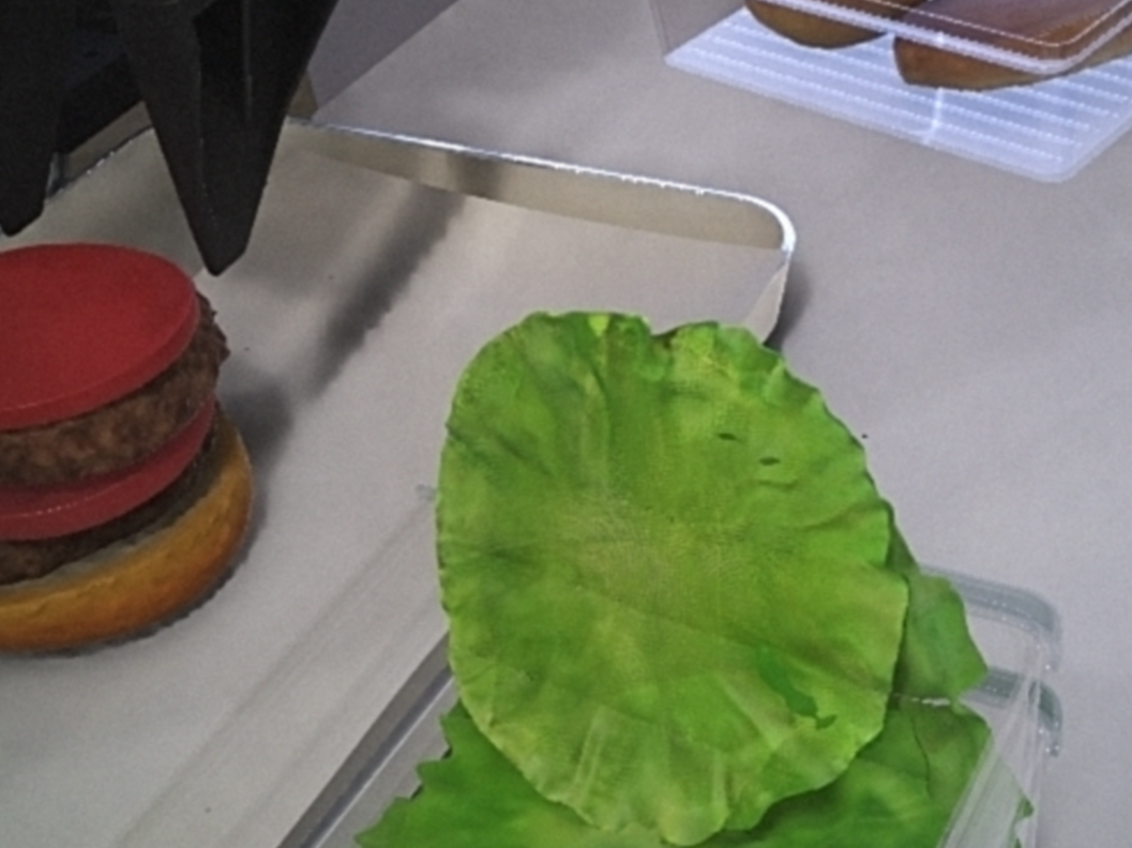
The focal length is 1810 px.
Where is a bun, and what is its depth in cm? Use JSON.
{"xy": [192, 549], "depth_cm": 45.9}
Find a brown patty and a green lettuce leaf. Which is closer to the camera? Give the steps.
Brown patty: at (70, 452), depth ≈ 43.3 cm
Green lettuce leaf: at (591, 473), depth ≈ 35.9 cm
Compare the depths: 35.9 < 43.3
Closer to the camera: green lettuce leaf
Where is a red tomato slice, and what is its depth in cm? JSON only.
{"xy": [38, 349], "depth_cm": 44.6}
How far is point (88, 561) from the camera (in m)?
0.45
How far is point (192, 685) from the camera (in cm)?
44.4
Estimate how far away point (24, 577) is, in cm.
45.0
